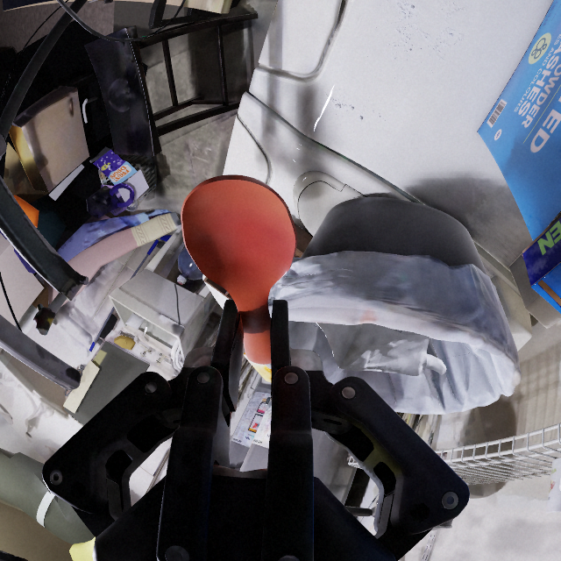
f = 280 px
<question>Relative to my gripper, is the white plastic panel at [309, 202] on the left or the right?
Options: left | right</question>
<answer>right</answer>
<question>How far would my fingertips travel in a straight line to get to the white panel at [291, 30]?
Options: 42.7 centimetres | 90.2 centimetres</question>
<answer>42.7 centimetres</answer>
<question>how far do the fingers have to go forward to get to the white plastic panel at [309, 202]
Options: 35.0 centimetres | 67.9 centimetres</question>
<answer>35.0 centimetres</answer>
